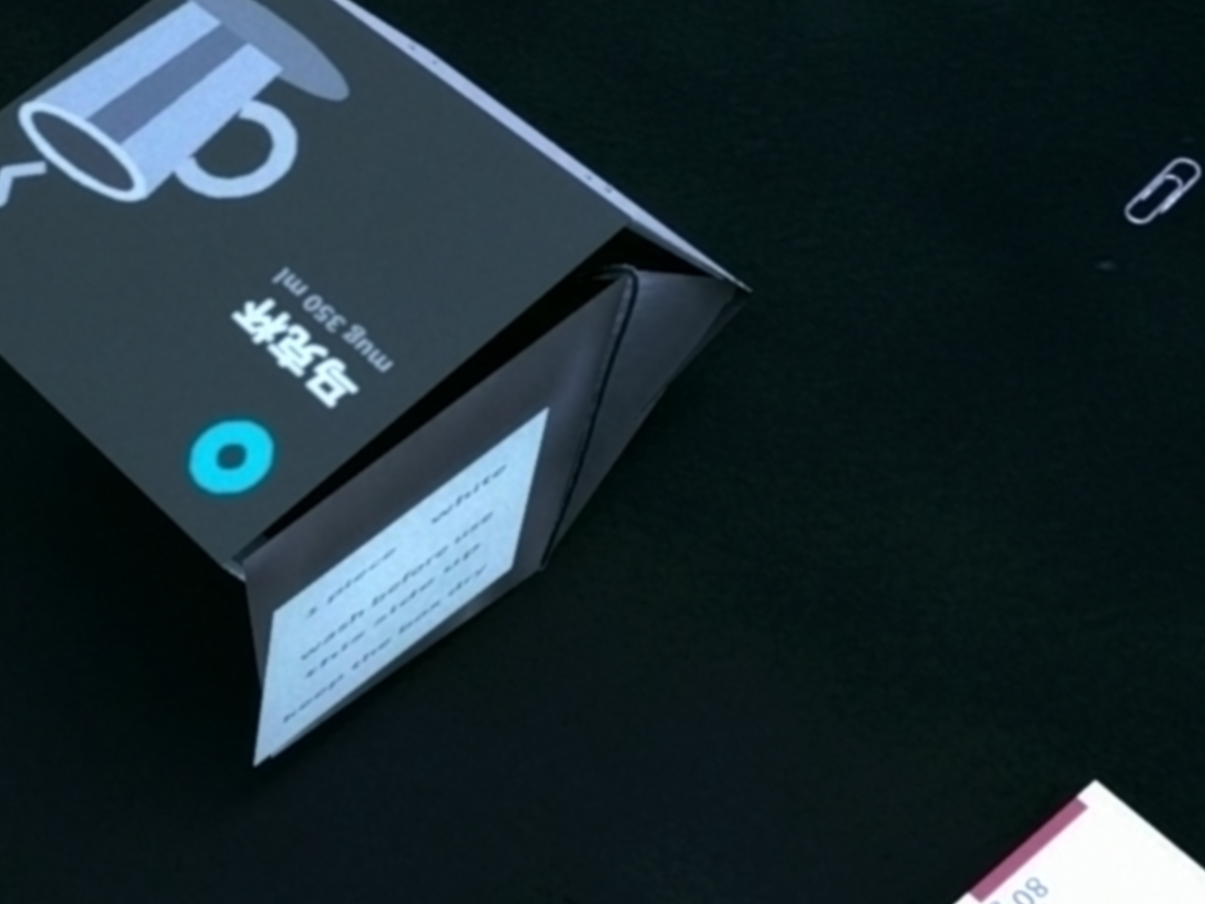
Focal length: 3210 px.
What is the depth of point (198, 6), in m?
0.63
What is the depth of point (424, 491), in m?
0.61
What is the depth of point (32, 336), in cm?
58.7
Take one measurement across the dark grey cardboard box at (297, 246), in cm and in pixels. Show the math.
True span ~ 14.2 cm
Endpoints: (129, 17), (535, 571)
Span in pixels = sqrt((535 - 129)**2 + (571 - 17)**2) = 687 px
